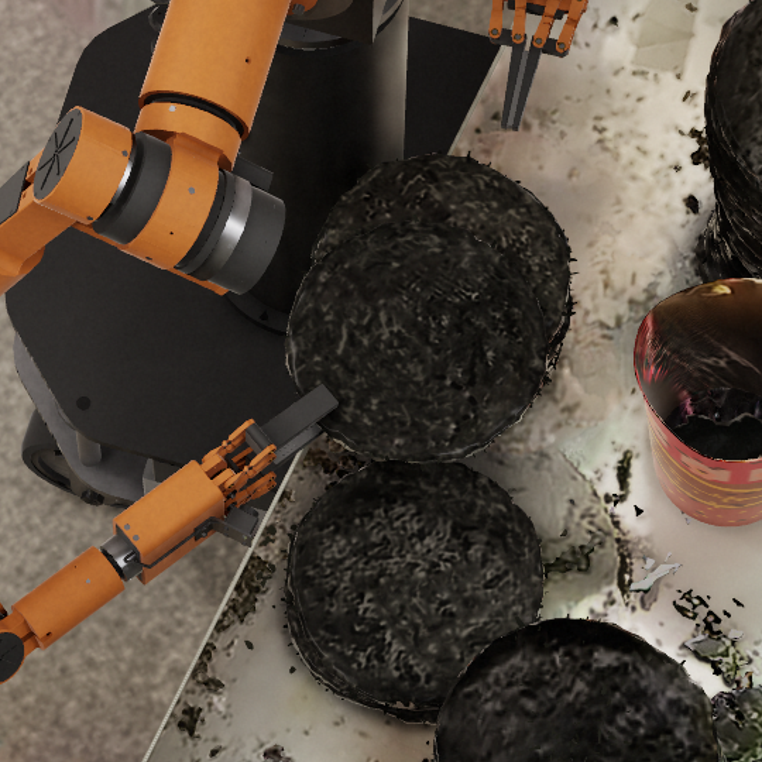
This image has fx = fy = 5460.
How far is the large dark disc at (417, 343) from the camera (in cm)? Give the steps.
Physical span ≈ 20.9 cm
Opposite edges: (292, 310), (542, 377)
Span in the image = √((542 − 292)² + (377 − 310)²) = 259 px
Distance = focal length × physical span ÷ span in the image = 5460 × 20.9 ÷ 259 = 440.6 cm
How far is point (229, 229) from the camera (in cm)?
380.9
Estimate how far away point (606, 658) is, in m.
4.17
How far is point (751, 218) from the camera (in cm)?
431.5
